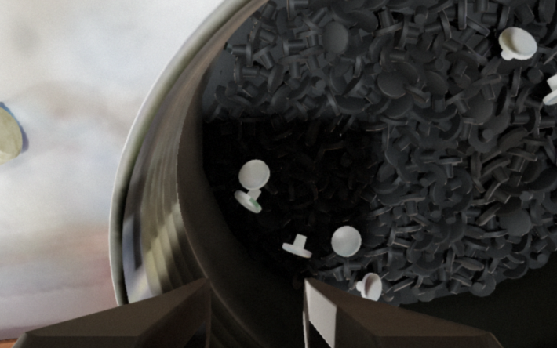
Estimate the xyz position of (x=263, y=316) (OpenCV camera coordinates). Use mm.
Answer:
(-8, 73, 260)

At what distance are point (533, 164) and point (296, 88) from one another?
0.124m

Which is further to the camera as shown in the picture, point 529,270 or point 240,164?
point 529,270

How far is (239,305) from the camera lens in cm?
25.0

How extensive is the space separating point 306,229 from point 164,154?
0.401 feet

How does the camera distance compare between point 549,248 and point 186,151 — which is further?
point 549,248

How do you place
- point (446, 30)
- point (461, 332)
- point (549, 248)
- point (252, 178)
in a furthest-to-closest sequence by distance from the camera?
point (549, 248), point (252, 178), point (446, 30), point (461, 332)

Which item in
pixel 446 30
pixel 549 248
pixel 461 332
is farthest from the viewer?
pixel 549 248

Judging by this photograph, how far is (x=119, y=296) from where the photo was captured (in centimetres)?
15.7

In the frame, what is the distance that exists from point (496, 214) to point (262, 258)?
12.6 cm

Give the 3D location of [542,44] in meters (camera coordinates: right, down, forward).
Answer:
(0.118, -0.058, 0.231)

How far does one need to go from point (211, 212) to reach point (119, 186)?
12.7cm

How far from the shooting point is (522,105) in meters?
0.242

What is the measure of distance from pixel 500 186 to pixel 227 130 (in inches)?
5.59

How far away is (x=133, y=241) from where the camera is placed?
0.156 metres

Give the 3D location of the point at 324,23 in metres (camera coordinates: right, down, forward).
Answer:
(0.021, -0.070, 0.234)

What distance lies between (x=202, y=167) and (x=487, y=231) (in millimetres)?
154

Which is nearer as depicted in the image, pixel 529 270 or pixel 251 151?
pixel 251 151

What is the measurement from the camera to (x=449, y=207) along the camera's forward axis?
0.268m

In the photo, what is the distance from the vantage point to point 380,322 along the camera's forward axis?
84mm

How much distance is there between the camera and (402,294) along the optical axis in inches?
11.64

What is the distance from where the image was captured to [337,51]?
0.764 feet

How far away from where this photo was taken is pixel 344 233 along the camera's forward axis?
0.862 ft
